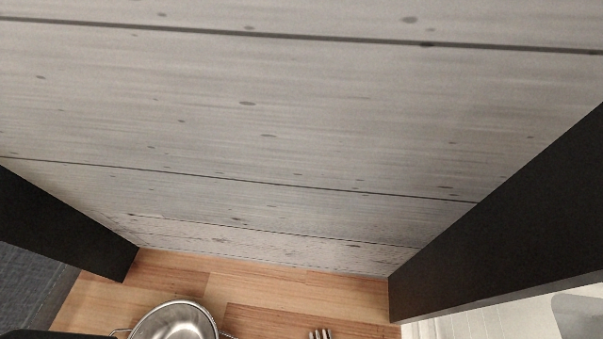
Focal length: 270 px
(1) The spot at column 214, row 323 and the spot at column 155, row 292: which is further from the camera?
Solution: The spot at column 155, row 292
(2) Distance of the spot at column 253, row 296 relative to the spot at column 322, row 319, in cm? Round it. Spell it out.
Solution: Nine centimetres
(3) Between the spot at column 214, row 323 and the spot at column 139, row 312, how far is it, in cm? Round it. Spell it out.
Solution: Ten centimetres
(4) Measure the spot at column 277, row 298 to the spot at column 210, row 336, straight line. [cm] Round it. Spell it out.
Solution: Eight centimetres
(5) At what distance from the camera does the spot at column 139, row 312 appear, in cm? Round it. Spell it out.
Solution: Thirty-one centimetres
